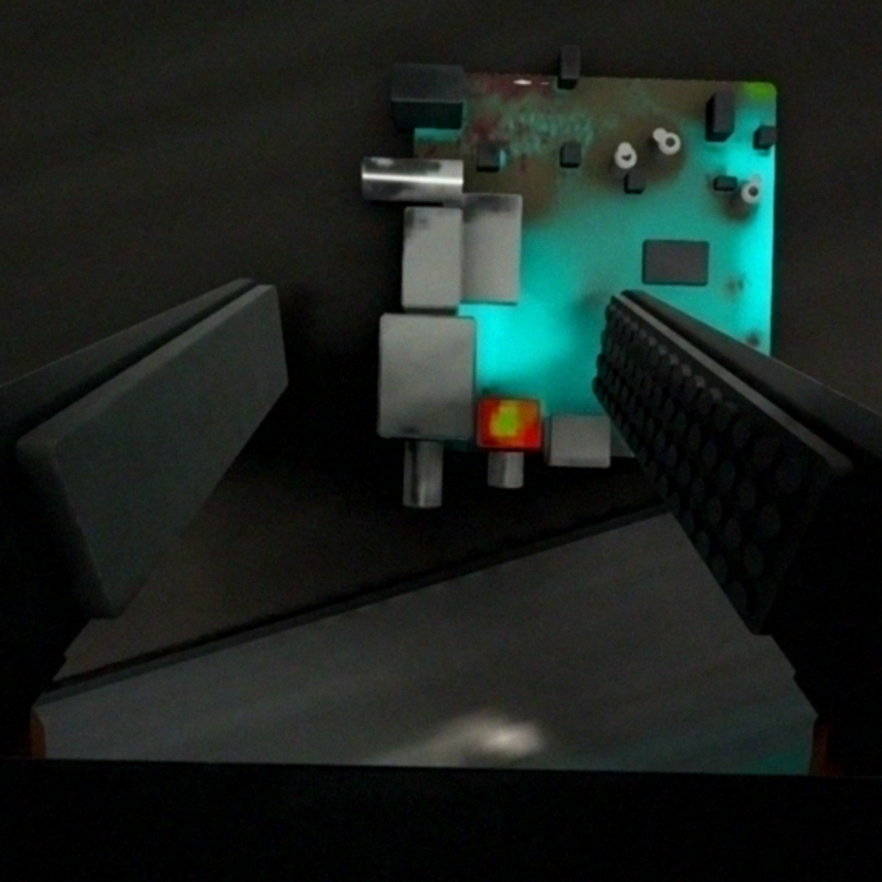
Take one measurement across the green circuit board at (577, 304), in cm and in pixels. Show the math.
Physical size ≈ 10.0 cm
Edge pixels: (562, 46), (588, 467)
Size in the image = √((588 - 562)² + (467 - 46)²) = 422 px
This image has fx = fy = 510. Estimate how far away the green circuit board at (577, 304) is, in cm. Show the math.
Depth = focal length × physical size / size in the image = 510 × 10.0 / 422 = 12.1 cm
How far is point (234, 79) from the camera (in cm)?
12.8
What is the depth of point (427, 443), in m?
0.113
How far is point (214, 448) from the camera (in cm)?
7.1
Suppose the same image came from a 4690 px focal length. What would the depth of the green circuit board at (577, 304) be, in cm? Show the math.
Depth = focal length × physical size / size in the image = 4690 × 10.0 / 422 = 111.1 cm
